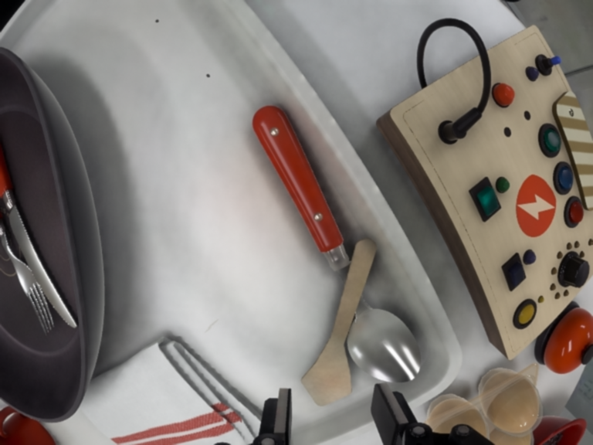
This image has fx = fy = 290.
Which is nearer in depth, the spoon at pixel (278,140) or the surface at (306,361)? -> the spoon at pixel (278,140)
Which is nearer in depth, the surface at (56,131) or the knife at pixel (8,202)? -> the surface at (56,131)
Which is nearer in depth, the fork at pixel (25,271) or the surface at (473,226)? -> the surface at (473,226)
